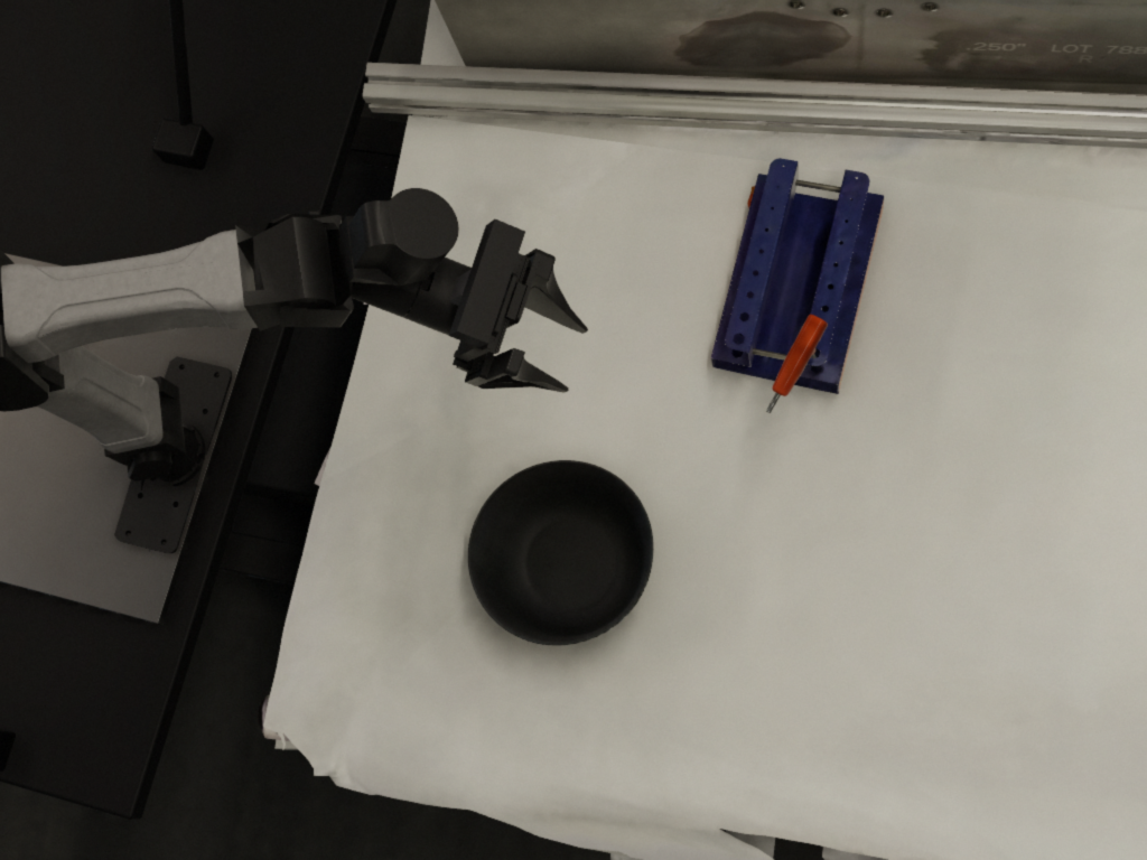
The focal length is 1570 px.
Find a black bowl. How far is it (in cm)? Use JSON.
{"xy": [544, 540], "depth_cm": 148.0}
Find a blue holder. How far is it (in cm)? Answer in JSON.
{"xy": [766, 293], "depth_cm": 144.5}
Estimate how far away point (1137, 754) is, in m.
1.355
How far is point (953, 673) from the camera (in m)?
1.396
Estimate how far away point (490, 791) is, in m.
1.396
